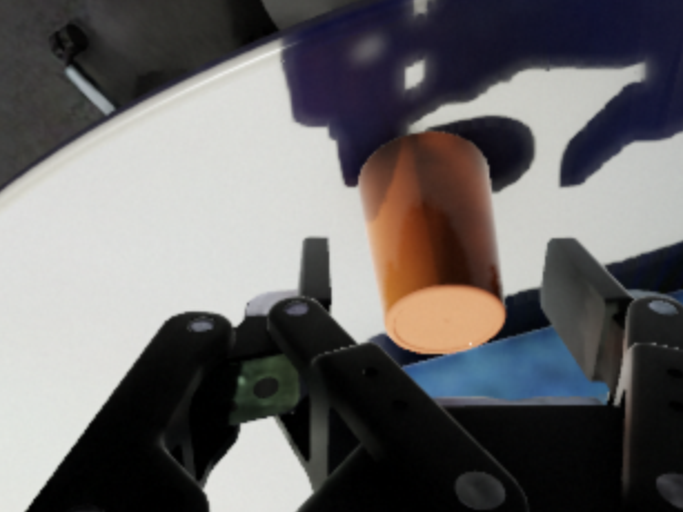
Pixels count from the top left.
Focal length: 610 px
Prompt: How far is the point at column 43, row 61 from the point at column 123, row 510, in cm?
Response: 145.6 cm

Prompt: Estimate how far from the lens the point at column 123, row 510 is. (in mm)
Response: 76 mm

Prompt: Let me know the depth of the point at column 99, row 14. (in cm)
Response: 123.2 cm

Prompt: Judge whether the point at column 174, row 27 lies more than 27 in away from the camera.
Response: Yes

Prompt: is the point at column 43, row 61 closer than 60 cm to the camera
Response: No

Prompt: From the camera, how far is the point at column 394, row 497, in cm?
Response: 8.3 cm

